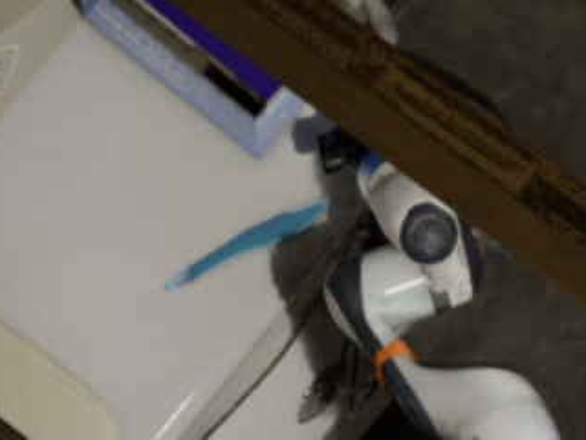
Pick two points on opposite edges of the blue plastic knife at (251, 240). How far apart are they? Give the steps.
Physical size ≈ 22.1 cm
Edge pixels: (165, 284), (325, 204)
Size in the image = √((325 − 165)² + (284 − 204)²) = 179 px
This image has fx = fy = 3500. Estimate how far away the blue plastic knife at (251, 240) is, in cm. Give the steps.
Distance = focal length × physical size ÷ size in the image = 3500 × 22.1 ÷ 179 = 432.1 cm
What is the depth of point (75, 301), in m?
4.29
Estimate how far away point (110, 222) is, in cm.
431.4
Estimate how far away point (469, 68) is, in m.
5.29
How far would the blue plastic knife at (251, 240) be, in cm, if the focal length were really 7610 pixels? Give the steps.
Distance = focal length × physical size ÷ size in the image = 7610 × 22.1 ÷ 179 = 939.6 cm
